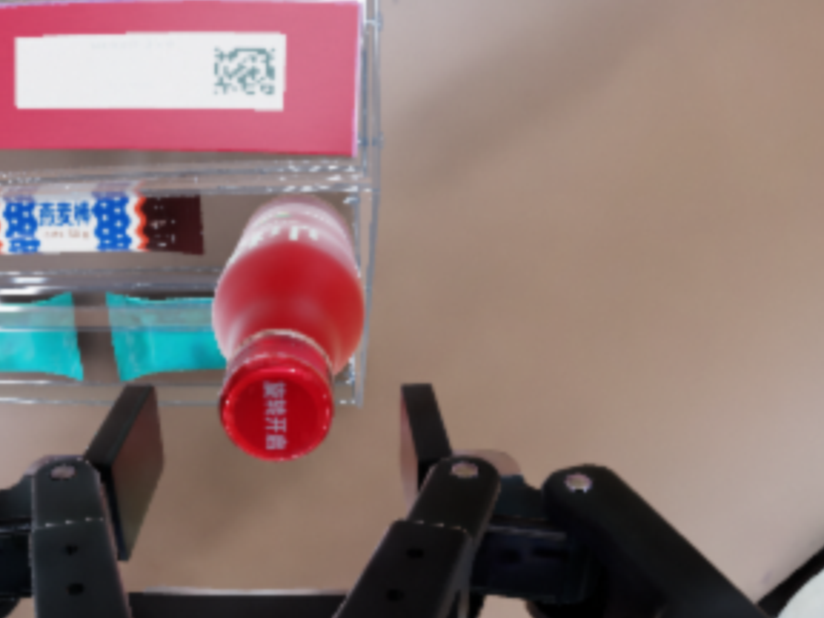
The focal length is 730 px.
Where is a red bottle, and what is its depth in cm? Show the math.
Position in the image: (304, 247)
Edge pixels: (220, 275), (363, 294)
Size in the image = sqrt((363 - 220)^2 + (294 - 275)^2) = 144 px
Physical size: about 4.6 cm
Depth = focal length * physical size / size in the image = 730 * 4.6 / 144 = 23.3 cm
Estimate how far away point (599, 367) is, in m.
0.449
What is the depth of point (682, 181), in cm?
41.8
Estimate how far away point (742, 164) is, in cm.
41.5
